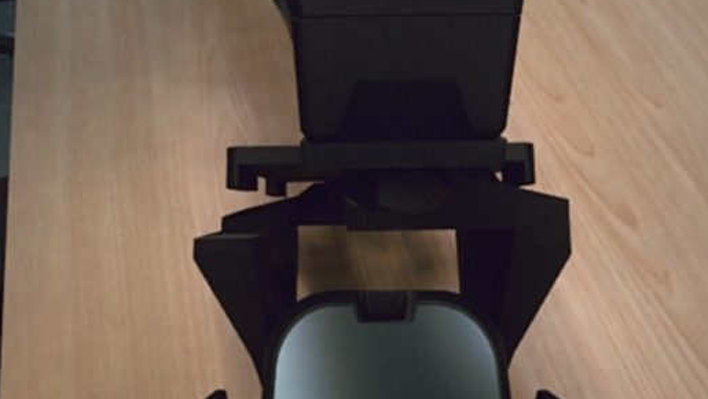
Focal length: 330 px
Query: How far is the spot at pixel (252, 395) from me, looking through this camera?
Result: 17.8 centimeters.
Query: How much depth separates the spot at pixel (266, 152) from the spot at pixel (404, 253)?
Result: 8.9 centimeters.
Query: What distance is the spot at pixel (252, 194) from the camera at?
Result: 21.0 centimeters.
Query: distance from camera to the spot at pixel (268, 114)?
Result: 22.6 centimeters.
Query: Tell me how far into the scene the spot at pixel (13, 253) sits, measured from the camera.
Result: 20.5 centimeters.
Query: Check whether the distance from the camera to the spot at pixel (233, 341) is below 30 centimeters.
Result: Yes.
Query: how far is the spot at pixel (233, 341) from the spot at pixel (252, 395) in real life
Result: 2.9 centimeters.
